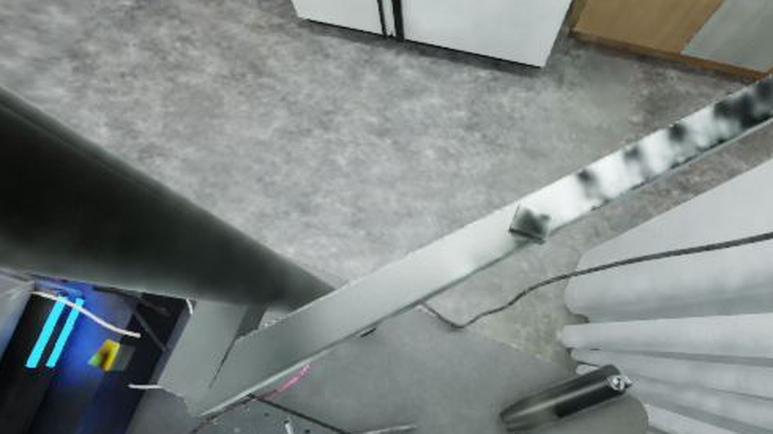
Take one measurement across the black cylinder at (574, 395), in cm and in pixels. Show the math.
Real size ≈ 15.0 cm
Opposite edges: (503, 422), (626, 376)
Size in pixels = √((626 - 503)² + (422 - 376)²) = 131 px
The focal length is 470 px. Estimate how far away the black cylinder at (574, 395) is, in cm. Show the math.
Depth = focal length · real size / size in pixels = 470 · 15.0 / 131 = 53.8 cm
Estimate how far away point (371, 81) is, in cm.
167.7
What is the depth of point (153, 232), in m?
0.098
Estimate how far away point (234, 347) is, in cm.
18.4
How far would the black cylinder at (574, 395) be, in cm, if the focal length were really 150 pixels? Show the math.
Depth = focal length · real size / size in pixels = 150 · 15.0 / 131 = 17.2 cm
